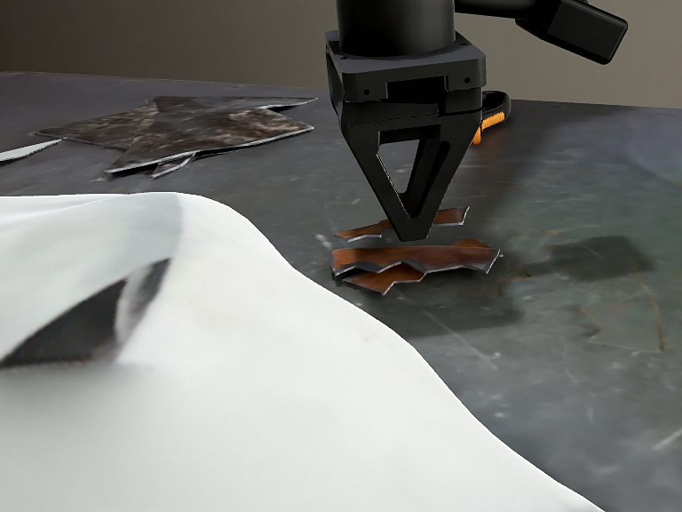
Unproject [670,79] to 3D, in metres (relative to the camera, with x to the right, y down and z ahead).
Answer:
(0.789, -0.423, 1.938)

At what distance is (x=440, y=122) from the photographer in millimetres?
381

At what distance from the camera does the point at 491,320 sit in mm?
393

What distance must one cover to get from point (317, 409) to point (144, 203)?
0.380 ft

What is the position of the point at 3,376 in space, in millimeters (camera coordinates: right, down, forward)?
(-98, 35, 234)

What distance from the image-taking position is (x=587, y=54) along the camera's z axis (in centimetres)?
39.0

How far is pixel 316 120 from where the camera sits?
738mm

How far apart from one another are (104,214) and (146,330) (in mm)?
69

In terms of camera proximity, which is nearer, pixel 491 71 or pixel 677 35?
pixel 677 35

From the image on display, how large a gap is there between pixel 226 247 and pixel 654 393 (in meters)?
0.185

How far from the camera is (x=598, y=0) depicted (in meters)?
1.953

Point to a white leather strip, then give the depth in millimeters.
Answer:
(21,151), 742 millimeters

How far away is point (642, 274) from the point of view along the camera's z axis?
41.7cm

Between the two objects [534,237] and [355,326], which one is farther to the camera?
[534,237]

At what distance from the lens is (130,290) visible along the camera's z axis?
0.813ft

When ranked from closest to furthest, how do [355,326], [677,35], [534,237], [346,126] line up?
1. [355,326]
2. [346,126]
3. [534,237]
4. [677,35]

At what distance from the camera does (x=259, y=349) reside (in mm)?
234

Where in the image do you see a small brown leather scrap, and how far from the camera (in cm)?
(369, 232), 43.6 cm

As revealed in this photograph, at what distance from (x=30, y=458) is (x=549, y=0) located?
0.302 metres
